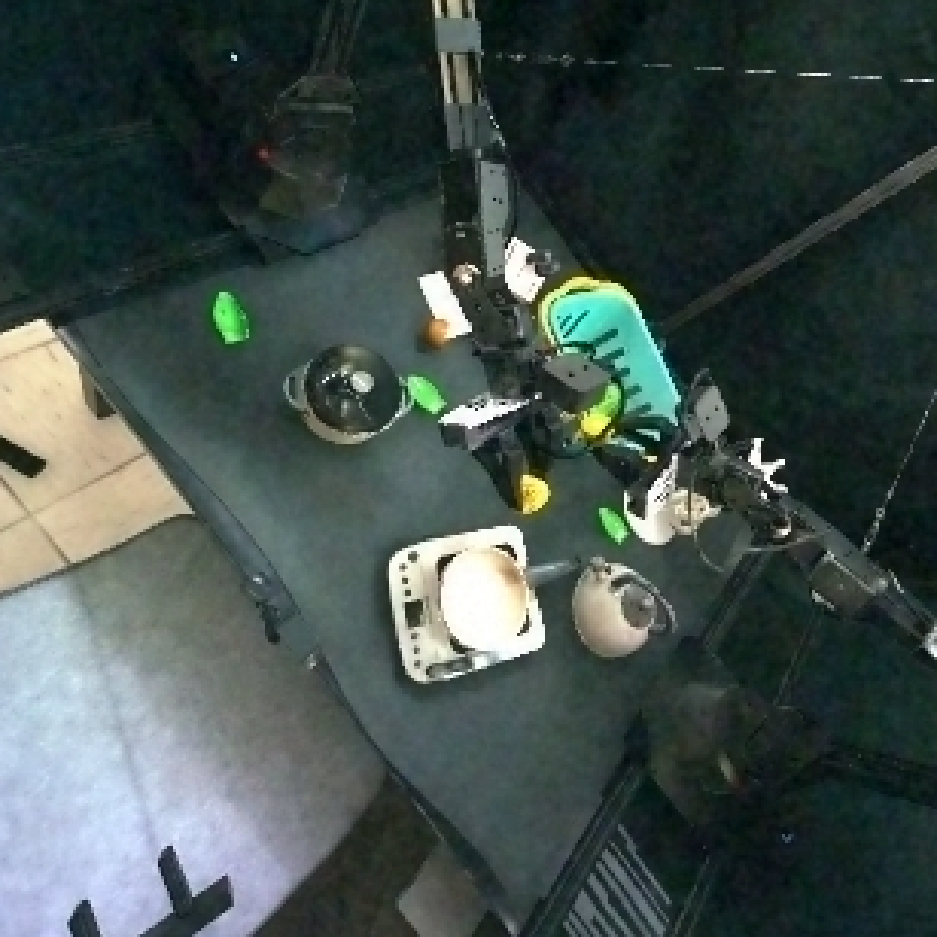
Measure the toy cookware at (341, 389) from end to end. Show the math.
Physical size ≈ 11.0 cm
Endpoints: (304, 389), (401, 389)
Apparent size = 401 − 304 = 97 px
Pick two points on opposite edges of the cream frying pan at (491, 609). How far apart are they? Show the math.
Physical size ≈ 10.5 cm
Endpoints: (463, 550), (526, 608)
Apparent size = √((526 − 463)² + (608 − 550)²) = 86 px
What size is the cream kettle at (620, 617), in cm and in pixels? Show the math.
Physical size ≈ 12.1 cm
Endpoints: (578, 575), (644, 641)
Apparent size = √((644 − 578)² + (641 − 575)²) = 93 px
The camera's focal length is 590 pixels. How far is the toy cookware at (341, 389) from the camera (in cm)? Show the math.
Distance = focal length × physical size / apparent size = 590 × 11.0 / 97 = 66.9 cm
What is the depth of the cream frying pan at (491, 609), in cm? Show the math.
Distance = focal length × physical size / apparent size = 590 × 10.5 / 86 = 72.0 cm
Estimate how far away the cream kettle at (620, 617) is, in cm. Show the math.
Distance = focal length × physical size / apparent size = 590 × 12.1 / 93 = 76.8 cm
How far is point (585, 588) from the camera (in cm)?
80.1
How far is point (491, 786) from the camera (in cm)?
67.9
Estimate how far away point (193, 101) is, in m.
0.73
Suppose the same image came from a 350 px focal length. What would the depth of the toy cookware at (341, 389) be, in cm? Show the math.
Distance = focal length × physical size / apparent size = 350 × 11.0 / 97 = 39.7 cm
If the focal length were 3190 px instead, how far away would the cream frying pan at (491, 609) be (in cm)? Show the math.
Distance = focal length × physical size / apparent size = 3190 × 10.5 / 86 = 389.5 cm
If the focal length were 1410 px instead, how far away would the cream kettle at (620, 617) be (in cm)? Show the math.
Distance = focal length × physical size / apparent size = 1410 × 12.1 / 93 = 183.5 cm
